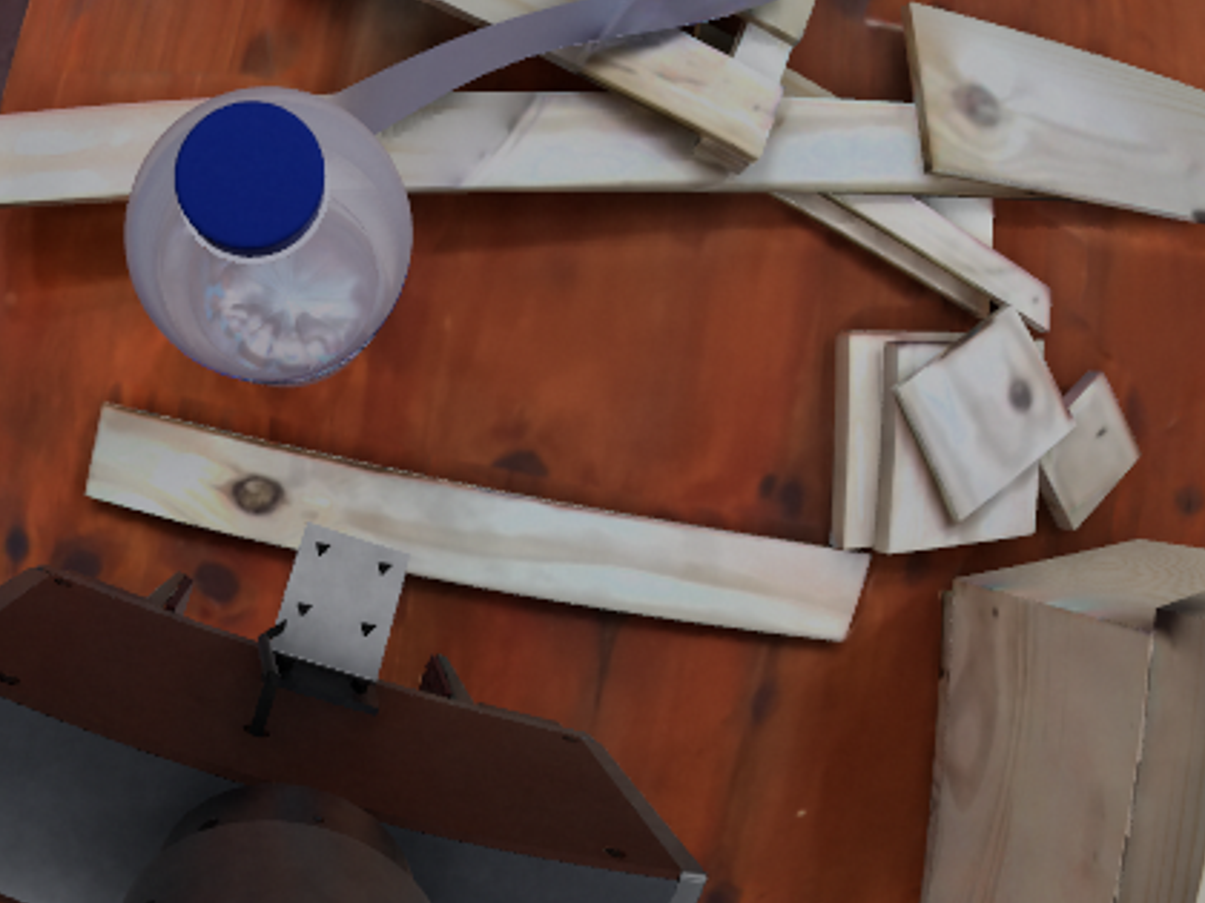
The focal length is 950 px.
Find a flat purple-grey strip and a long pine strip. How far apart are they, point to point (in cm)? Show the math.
Flat purple-grey strip: at (672, 7), depth ~ 43.4 cm
Long pine strip: at (664, 563), depth ~ 45.8 cm
Offset in the image plane ~ 27.1 cm
Depth offset = 45.8 - 43.4 = 2.4 cm
Distance = sqrt(offset in the image plane**2 + depth offset**2) = sqrt(27.1**2 + 2.4**2) = 27.2 cm
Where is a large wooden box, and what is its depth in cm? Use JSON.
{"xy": [1106, 881], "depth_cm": 33.8}
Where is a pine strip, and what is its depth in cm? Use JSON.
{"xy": [974, 130], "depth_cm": 49.0}
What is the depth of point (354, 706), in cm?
19.7
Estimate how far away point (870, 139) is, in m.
0.480
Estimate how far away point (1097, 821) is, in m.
0.353
